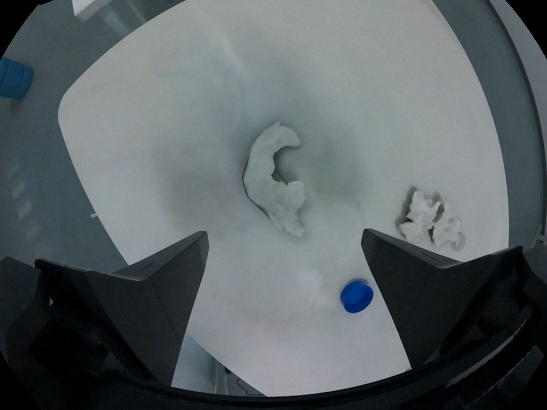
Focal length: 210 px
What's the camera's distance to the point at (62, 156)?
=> 78 cm
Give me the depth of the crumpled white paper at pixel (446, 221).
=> 20 cm
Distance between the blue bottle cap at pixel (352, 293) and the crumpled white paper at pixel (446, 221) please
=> 15 cm
